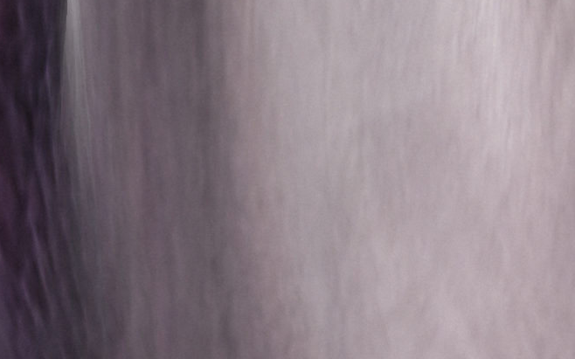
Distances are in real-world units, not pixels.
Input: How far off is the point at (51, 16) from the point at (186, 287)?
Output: 0.015 m.
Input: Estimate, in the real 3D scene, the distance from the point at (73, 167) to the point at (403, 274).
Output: 0.014 m.
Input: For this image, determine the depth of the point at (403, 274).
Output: 0.043 m.
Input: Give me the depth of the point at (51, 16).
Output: 0.046 m.
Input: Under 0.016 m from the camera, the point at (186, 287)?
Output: No.
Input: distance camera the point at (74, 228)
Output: 0.045 m.
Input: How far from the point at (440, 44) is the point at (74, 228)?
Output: 0.017 m.
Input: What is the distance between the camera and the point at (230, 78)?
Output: 0.034 m.
